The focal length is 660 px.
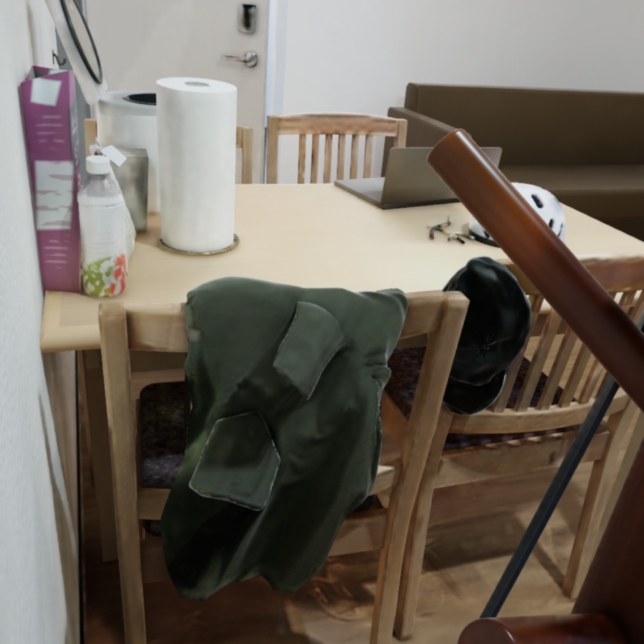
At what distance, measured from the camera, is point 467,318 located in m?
1.002

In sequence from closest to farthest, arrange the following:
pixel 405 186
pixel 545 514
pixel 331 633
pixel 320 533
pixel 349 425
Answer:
pixel 545 514 → pixel 349 425 → pixel 320 533 → pixel 331 633 → pixel 405 186

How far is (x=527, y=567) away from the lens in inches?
64.09

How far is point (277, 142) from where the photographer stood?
2.094 m

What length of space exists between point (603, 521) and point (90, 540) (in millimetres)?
1246

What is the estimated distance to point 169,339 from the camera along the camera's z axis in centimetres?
79.4

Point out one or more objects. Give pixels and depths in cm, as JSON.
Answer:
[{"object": "purple package", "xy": [46, 136], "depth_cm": 94.5}, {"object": "dark green jacket", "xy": [280, 437], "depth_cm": 78.2}, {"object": "paper towel roll", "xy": [203, 149], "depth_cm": 113.2}]

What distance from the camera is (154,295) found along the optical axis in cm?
105.2

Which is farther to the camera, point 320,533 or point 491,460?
point 491,460

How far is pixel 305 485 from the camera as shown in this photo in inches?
31.91

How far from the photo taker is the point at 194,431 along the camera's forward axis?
80.9 centimetres

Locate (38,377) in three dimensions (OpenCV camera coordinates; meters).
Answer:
(-0.370, 0.072, 0.861)

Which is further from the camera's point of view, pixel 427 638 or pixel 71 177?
pixel 427 638

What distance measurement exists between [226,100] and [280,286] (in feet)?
1.593

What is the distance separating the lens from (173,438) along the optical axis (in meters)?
1.231

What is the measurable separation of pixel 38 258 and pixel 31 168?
13.9 centimetres

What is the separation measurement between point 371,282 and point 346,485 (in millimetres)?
466

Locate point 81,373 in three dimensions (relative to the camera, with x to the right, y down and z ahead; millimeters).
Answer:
(-585, 125, 1603)
